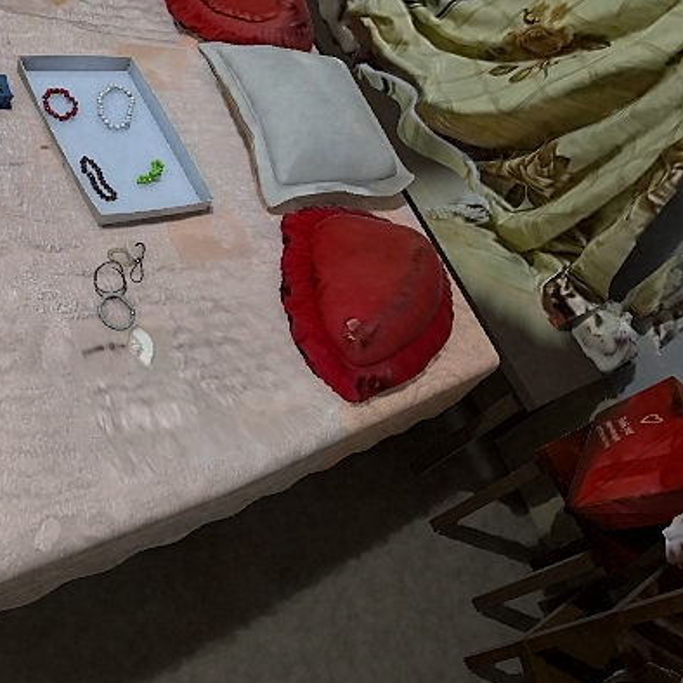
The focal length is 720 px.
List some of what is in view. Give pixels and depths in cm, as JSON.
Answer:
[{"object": "pale grey pillow", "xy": [286, 122], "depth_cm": 142.8}, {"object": "shallow rectangular tray", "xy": [113, 162], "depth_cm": 129.7}, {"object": "red frilled pillow", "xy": [366, 309], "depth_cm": 129.3}]

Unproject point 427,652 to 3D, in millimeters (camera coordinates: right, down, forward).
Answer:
(202, 733, 1675)

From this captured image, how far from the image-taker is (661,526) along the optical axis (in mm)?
1536

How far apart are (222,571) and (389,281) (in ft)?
2.395

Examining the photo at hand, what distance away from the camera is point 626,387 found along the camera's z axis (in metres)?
1.788

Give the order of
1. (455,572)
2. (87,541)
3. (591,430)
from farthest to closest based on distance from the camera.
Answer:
(455,572), (591,430), (87,541)

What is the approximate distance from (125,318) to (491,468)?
4.126ft

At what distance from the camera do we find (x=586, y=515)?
140.8 centimetres

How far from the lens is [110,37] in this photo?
56.80 inches

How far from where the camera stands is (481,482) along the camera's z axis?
201.2cm

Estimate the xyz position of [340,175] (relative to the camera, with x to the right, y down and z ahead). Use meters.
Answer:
(-0.001, -0.340, 1.478)

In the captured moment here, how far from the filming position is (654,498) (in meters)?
1.288

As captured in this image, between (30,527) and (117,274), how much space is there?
42.6cm

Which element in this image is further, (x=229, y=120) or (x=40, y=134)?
(x=229, y=120)

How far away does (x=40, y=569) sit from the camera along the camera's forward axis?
0.938 m

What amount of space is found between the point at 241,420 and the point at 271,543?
1.909ft

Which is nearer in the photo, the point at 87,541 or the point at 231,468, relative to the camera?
the point at 87,541

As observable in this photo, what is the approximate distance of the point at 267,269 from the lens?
1.342 m
